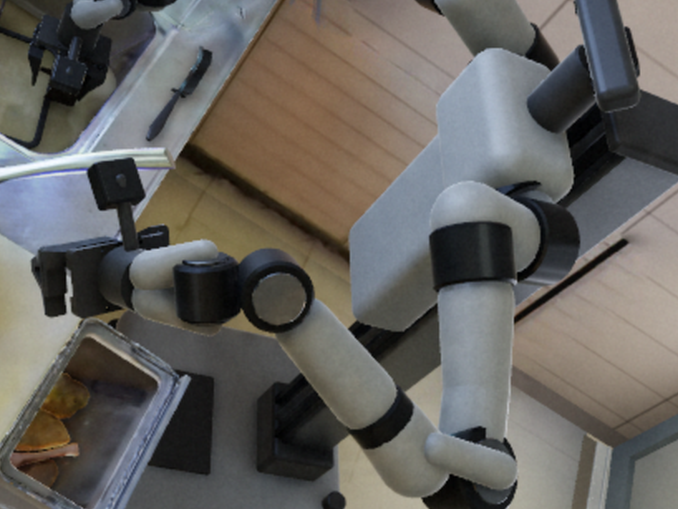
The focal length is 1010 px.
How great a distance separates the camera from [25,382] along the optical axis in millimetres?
1130

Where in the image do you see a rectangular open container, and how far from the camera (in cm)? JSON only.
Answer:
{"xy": [131, 393], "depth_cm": 138.9}

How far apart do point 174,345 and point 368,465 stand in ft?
1.924

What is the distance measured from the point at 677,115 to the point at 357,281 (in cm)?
47.9

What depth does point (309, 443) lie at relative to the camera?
6.088ft

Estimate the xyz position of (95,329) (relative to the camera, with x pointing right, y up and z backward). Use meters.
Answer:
(-0.320, -0.098, -1.319)

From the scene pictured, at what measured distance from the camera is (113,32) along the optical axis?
160.1 centimetres

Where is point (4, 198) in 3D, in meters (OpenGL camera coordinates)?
(-0.414, 0.070, -1.247)

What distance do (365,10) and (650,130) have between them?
0.878 metres

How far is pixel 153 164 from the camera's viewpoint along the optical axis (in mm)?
1192

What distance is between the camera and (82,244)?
94.0 cm

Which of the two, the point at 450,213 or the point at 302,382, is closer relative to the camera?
the point at 450,213

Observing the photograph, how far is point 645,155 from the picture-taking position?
117.6 cm

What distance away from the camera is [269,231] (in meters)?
2.486

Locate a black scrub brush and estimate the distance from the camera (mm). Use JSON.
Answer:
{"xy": [154, 130], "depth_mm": 1406}

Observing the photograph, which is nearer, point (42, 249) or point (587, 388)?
point (42, 249)

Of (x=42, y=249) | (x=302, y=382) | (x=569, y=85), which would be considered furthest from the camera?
(x=302, y=382)

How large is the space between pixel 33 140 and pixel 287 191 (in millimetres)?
934

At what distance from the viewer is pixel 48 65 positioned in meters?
1.578
